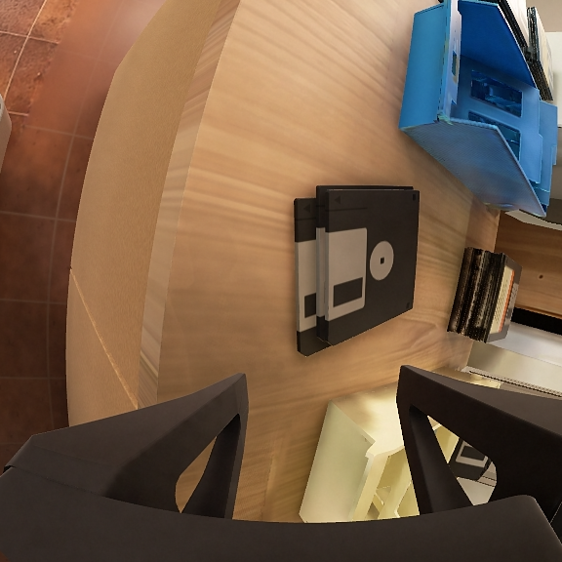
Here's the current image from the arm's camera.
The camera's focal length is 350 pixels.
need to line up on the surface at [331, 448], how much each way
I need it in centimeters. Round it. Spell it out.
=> Right by one centimetre, down by eleven centimetres
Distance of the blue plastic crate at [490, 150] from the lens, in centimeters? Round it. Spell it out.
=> Twenty-two centimetres
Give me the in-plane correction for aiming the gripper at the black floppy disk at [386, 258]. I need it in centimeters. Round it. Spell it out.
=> Right by five centimetres, up by one centimetre
